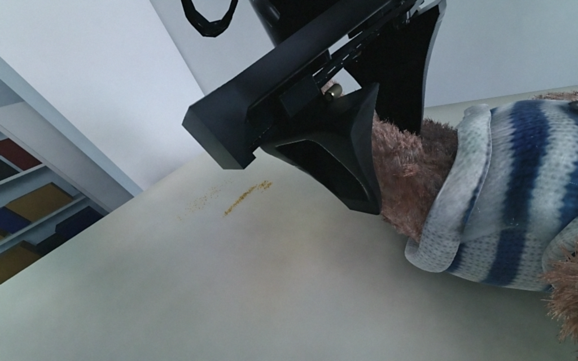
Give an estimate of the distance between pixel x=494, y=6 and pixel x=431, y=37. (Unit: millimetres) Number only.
260
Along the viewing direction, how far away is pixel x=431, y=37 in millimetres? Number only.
90
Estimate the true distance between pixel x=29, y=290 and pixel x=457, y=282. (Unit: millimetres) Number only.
573
